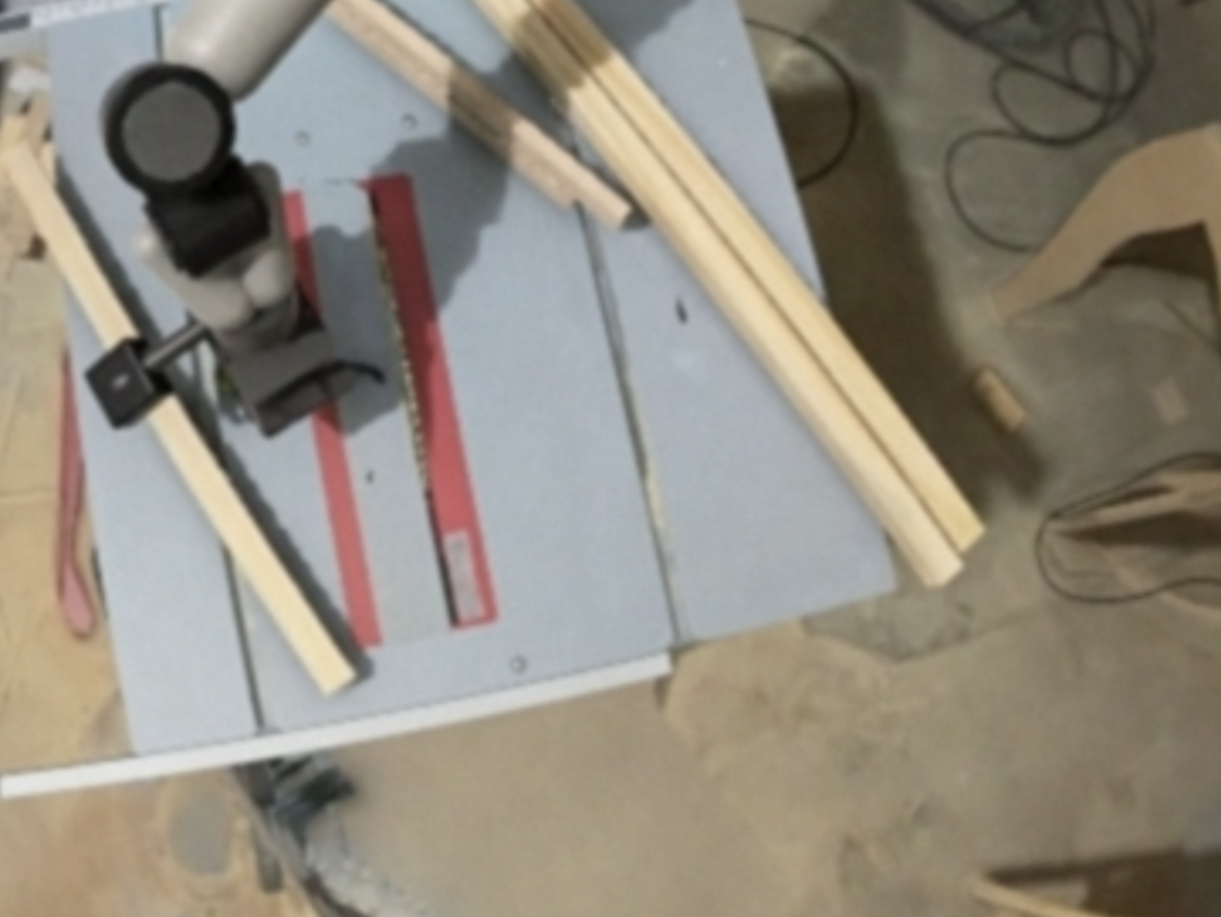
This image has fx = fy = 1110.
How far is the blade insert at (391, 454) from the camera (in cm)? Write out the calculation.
Physical size ~ 33.5 cm
Endpoints: (336, 179), (427, 635)
Size in pixels = sqrt((427 - 336)**2 + (635 - 179)**2) = 465 px
Distance from the camera = focal length * physical size / size in pixels = 1110 * 33.5 / 465 = 80.0 cm
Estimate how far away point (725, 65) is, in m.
0.871
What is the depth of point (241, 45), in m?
0.496
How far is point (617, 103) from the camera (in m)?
0.828
